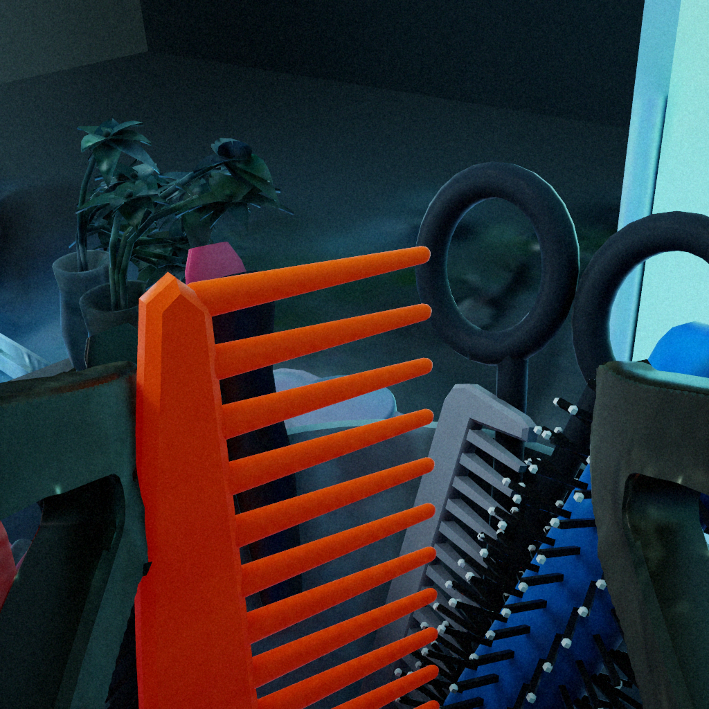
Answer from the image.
Estimate the camera's range to the orange comb at <202, 670>. In centimetres, please. Round it.
Answer: 9 centimeters
How much distance separates the camera from the blue round brush at <532, 663> (centimetres)? Round it.
Answer: 12 centimeters
depth from camera for the scissors at <599, 304>
In centimetres, please. Round it.
Answer: 13 centimeters
In this picture, how far from the camera is the spot at pixel <151, 199> (centimetres)? Round it.
Answer: 87 centimeters
What depth does the camera see the potted plant at <243, 165> at (centimetres)? Round it.
Answer: 84 centimeters
Checking: how far is the spot at pixel <151, 530> from my camera right now (centimetres)? Round it.
Answer: 8 centimeters
Depth-wise, which is further back, the spot at pixel <687, 347> or the spot at pixel <41, 677>?
Answer: the spot at pixel <687, 347>
the depth at the spot at pixel <133, 631> (centimetres)? Round it.
Answer: 13 centimeters
